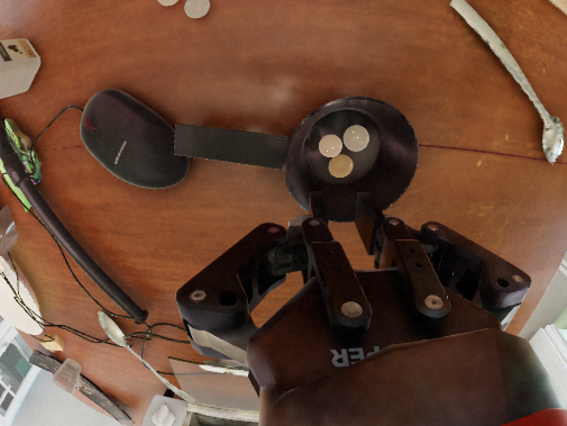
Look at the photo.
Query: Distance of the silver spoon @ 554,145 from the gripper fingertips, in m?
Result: 0.240 m.
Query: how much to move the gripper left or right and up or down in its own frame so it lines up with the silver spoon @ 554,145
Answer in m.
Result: Right by 0.232 m, up by 0.045 m.
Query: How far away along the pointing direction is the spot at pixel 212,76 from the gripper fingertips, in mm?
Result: 63 mm.
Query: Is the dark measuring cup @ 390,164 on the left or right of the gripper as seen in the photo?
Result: Right.
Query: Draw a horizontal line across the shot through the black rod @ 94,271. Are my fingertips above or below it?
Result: Above.
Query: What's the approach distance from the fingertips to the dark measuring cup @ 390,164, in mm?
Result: 42 mm.
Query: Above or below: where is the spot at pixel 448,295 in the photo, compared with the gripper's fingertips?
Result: Below.
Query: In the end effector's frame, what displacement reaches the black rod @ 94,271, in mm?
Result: Left by 237 mm, down by 99 mm, forward by 44 mm.
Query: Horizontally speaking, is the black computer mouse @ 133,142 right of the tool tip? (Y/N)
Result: N.
